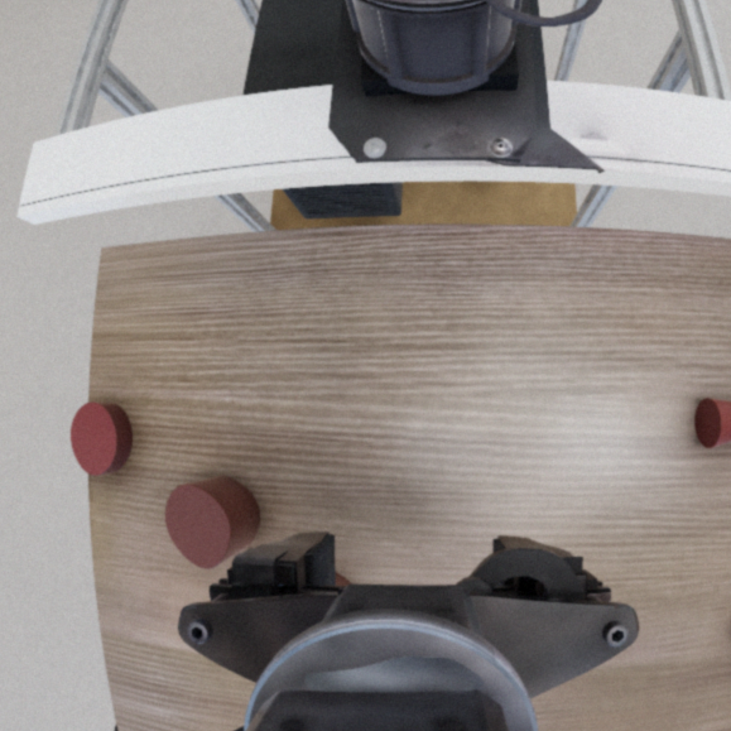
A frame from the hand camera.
Operator: Report the depth value at the red disc at (94, 442). Roughly is fine.
Robot: About 11 inches from the camera.
Operator: What depth does the camera see the red cylinder at (234, 511) at? Roughly is fine.
Robot: Close to 10 inches.
Operator: Need depth of point (678, 409) from the camera. Roughly is fine.
Robot: It's about 9 inches away.
Operator: How far back is point (174, 491) relative to point (364, 676), as seen by the camera? Roughly is fine.
Robot: 7 inches.
Operator: Where along the depth axis is point (498, 47), counting from the camera? Roughly is fine.
Robot: It's about 10 inches away.
